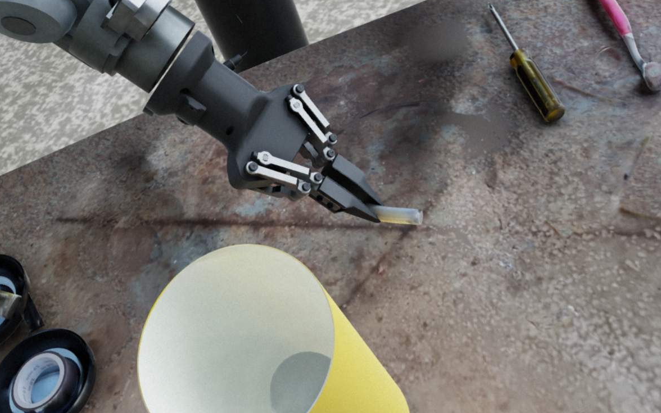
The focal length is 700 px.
Prompt: How far is the yellow handled screwdriver @ (541, 92) from where the picture was taken? Report lengths in millimetres.
Response: 660

Prompt: Camera-to-spot at pixel (48, 214) range? Report lengths in millimetres.
Response: 758

Prompt: Would you say the spot at pixel (273, 405) lies more than 200 mm from where the camera is? Answer yes or no.
Response: yes

Prompt: Please report the distance between the lens and the tape roll @ (26, 386). Report lengths in millimetres.
Response: 628

Prompt: Is the gap between the camera and the translucent glue stick @ (381, 211) smaller than 400 mm? Answer yes or no.
Response: no

Prompt: From the viewpoint of this shot, is the spot at pixel (415, 99) under 1000 mm away? Answer yes or no.
Response: yes

Prompt: Given the pink toothbrush @ (655, 80) and the spot at pixel (347, 92), return the one farther from the camera.
Response: spot at pixel (347, 92)

Prompt: Out of the spot at pixel (188, 229) and the spot at pixel (100, 108), which one is the farther away?
Response: spot at pixel (100, 108)

